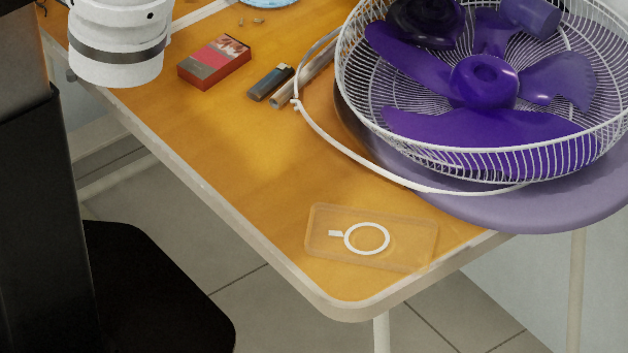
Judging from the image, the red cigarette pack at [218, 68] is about 0.1 m long.
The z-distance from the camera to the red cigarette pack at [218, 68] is 2.7 m.
